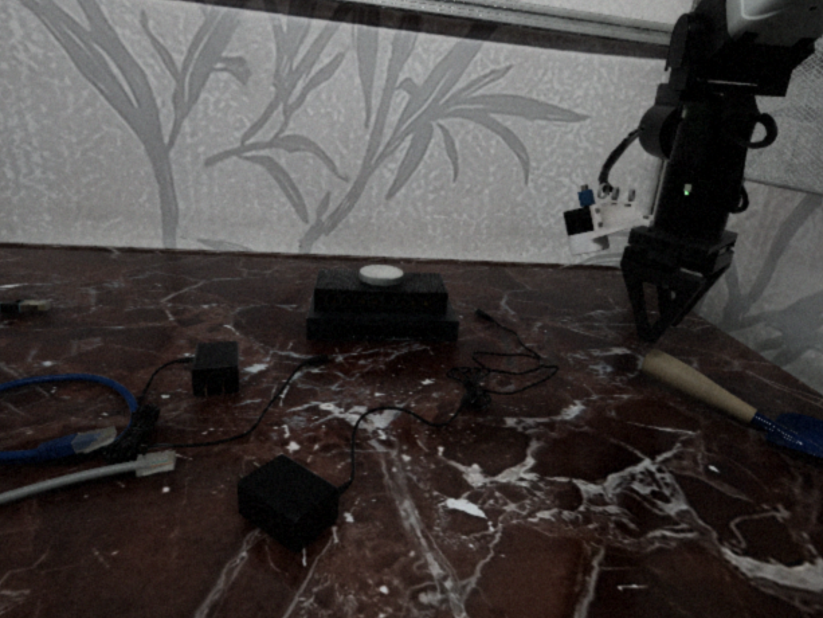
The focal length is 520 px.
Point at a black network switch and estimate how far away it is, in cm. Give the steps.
Position in the image: (340, 293)
Edges: (314, 289), (448, 293)
Size in the image = sqrt((448 - 314)^2 + (293 - 289)^2) = 134 px
Real size ≈ 13.9 cm
Depth = focal length * real size / size in the image = 520 * 13.9 / 134 = 53.9 cm
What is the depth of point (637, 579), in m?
0.295
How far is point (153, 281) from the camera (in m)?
0.650
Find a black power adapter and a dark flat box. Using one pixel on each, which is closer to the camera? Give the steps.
Black power adapter: pixel (274, 499), depth ≈ 29.2 cm
Dark flat box: pixel (411, 325), depth ≈ 54.8 cm
Compare the depths: 29.2 < 54.8
Closer to the camera: black power adapter
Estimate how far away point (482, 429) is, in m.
0.419
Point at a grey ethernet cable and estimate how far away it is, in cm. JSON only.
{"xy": [151, 461], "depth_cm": 33.0}
